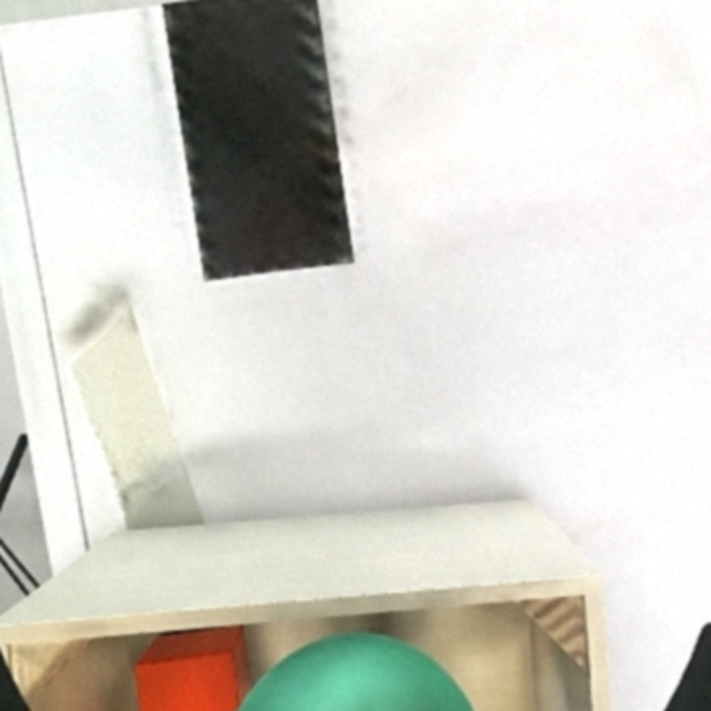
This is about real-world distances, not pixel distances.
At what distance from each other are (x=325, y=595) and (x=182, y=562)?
4.9 cm

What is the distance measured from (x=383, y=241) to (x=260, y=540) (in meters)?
0.10

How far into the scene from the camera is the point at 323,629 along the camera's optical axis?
0.628ft

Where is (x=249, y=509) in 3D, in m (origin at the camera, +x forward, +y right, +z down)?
(0.196, -0.032, 0.048)

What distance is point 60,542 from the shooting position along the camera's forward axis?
197 millimetres

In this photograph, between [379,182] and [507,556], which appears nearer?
[507,556]

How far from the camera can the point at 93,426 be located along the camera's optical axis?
19.5 centimetres

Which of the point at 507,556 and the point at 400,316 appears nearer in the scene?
the point at 507,556

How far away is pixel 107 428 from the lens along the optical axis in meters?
0.20

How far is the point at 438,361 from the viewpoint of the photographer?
19.1 cm

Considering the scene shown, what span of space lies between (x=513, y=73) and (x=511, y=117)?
14mm

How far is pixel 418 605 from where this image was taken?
0.432 feet

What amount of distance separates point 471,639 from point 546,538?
5.5 centimetres

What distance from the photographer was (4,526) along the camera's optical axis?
1053 mm

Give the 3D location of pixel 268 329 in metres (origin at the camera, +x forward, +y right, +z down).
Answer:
(0.193, -0.026, -0.009)

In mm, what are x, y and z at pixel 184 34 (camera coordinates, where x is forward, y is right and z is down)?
(188, -52, -100)

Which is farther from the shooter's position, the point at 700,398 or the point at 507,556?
the point at 700,398

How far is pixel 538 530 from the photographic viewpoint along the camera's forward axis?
161 mm

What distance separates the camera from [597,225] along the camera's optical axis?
18.7 centimetres

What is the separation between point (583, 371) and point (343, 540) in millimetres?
91

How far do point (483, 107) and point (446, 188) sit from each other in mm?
28
